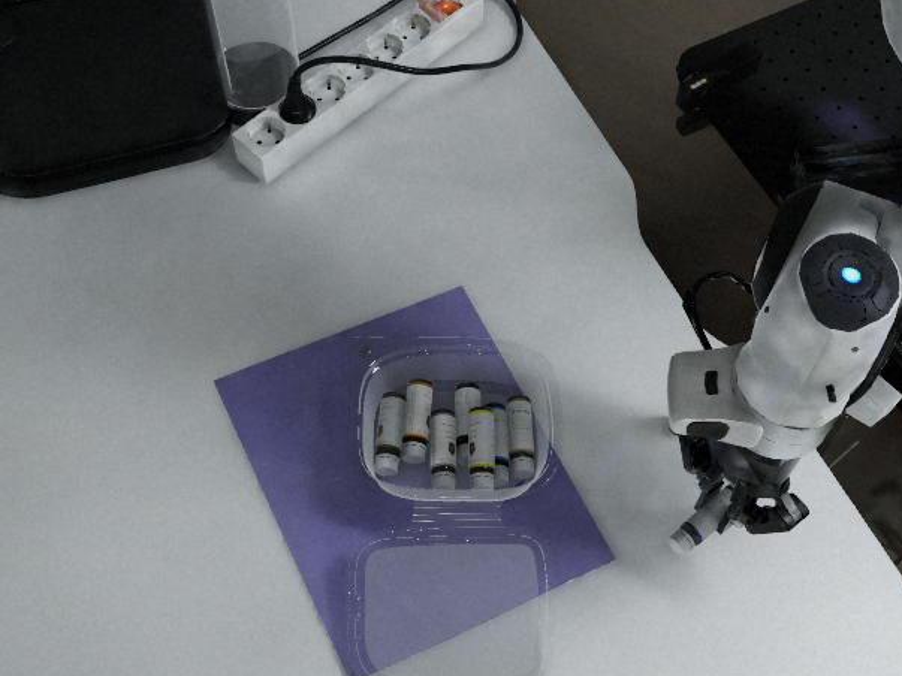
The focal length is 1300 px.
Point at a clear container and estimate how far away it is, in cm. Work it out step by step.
Location: (247, 54)
Edges: (211, 32), (291, 14)
Span in pixels = √((291 − 211)² + (32 − 14)²) = 82 px
Physical span ≈ 8.0 cm
Distance from the camera = focal length × physical span / span in pixels = 1300 × 8.0 / 82 = 126.8 cm
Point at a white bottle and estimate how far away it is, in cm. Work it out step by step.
Location: (479, 458)
Edges: (481, 406), (481, 472)
Span in pixels = 472 − 406 = 66 px
Physical span ≈ 6.3 cm
Distance from the camera = focal length × physical span / span in pixels = 1300 × 6.3 / 66 = 124.1 cm
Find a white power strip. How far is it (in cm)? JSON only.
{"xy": [361, 83], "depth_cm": 136.2}
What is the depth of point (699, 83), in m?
1.37
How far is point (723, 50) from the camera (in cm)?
143.8
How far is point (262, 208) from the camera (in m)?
1.33
